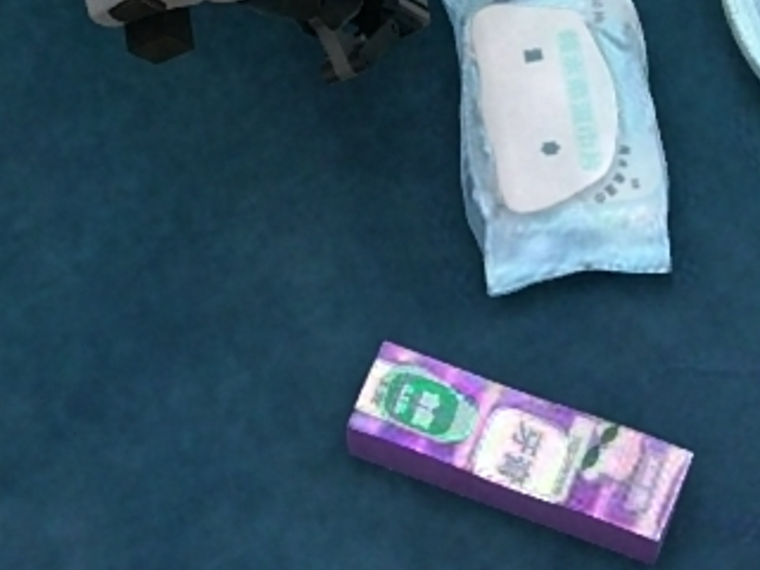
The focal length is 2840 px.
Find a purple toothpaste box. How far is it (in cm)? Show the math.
Pixel: (594, 466)
Edge pixels: (361, 394), (674, 508)
Span in the image = √((674 - 361)² + (508 - 394)²) = 333 px
Physical span ≈ 18.2 cm
Depth = focal length · physical span / span in the image = 2840 · 18.2 / 333 = 155.2 cm
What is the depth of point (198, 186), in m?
1.645
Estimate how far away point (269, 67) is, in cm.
166.5
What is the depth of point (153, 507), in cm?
158.9
